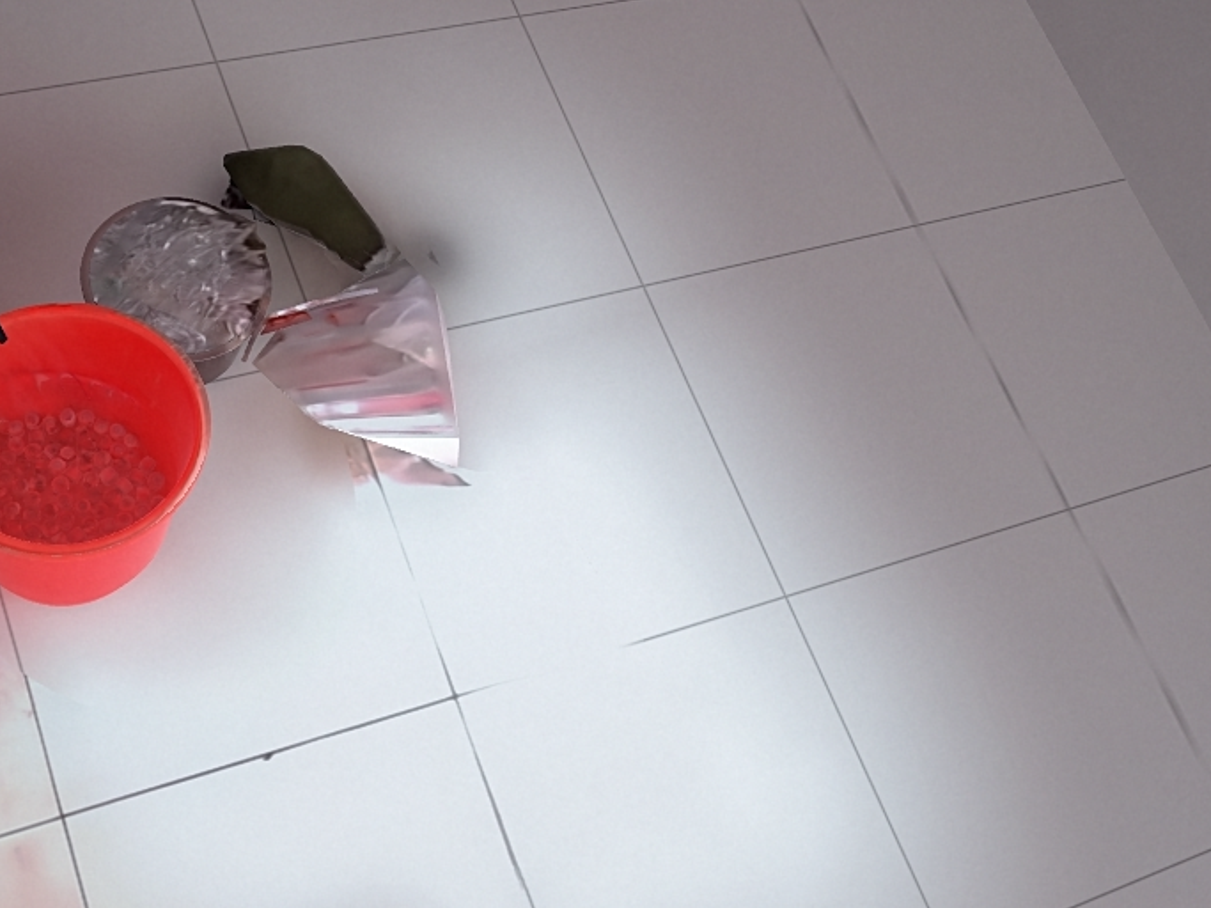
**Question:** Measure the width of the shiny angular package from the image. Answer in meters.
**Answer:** 0.31 meters

